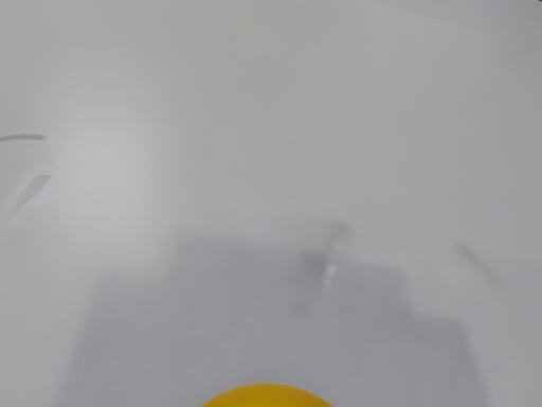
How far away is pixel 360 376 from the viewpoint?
0.168 meters

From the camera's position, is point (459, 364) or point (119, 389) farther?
point (459, 364)

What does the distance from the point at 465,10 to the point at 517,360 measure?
18.15 inches

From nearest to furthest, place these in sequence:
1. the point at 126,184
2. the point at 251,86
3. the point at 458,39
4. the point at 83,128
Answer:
the point at 126,184
the point at 83,128
the point at 251,86
the point at 458,39

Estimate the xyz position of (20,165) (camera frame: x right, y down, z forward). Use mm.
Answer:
(-107, -16, 202)

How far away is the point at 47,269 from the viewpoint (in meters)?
0.169

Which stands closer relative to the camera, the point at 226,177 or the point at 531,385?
the point at 531,385

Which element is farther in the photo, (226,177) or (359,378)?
(226,177)

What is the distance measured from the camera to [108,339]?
0.156 metres

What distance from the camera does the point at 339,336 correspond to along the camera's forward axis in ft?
0.584

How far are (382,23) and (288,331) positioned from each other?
35.1 centimetres

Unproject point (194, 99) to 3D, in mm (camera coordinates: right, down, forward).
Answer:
(-44, -60, 271)

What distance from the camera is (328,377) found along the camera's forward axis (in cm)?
16.5

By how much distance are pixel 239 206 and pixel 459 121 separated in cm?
19.5

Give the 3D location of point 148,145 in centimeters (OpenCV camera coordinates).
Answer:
(-6.0, -2.8, 23.1)

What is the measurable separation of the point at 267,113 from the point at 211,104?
0.033m

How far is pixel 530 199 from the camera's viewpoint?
0.917ft

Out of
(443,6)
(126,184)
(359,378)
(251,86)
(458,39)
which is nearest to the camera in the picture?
(359,378)

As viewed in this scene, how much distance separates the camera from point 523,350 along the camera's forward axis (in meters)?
0.195

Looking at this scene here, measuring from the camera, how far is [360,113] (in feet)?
1.000

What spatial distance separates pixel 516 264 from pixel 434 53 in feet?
0.797

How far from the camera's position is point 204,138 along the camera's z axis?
0.247 m

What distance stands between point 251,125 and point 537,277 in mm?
165
